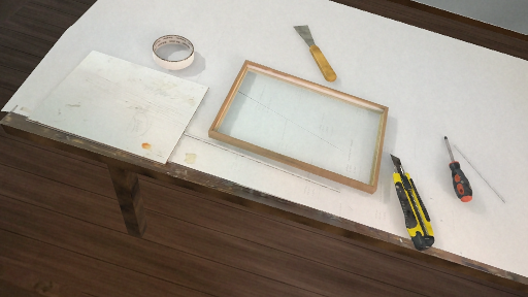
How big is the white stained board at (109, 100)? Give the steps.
True span ≈ 25.4 cm
Edges: (59, 84), (187, 126)
Apparent span = √((187 - 59)² + (126 - 84)²) = 135 px
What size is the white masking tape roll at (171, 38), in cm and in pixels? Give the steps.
True span ≈ 8.6 cm
Edges: (152, 52), (193, 52)
Apparent span = 193 - 152 = 41 px
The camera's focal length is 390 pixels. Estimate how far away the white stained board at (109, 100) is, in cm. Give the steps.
Distance = focal length × true span / apparent span = 390 × 25.4 / 135 = 73.4 cm
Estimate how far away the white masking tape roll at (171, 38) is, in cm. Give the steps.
Distance = focal length × true span / apparent span = 390 × 8.6 / 41 = 81.8 cm
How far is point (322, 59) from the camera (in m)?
0.877
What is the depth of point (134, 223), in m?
1.208
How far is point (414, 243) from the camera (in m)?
0.636
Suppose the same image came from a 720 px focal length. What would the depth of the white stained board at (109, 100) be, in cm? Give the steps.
Distance = focal length × true span / apparent span = 720 × 25.4 / 135 = 135.5 cm
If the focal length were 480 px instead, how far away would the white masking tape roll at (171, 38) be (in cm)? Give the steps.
Distance = focal length × true span / apparent span = 480 × 8.6 / 41 = 100.7 cm
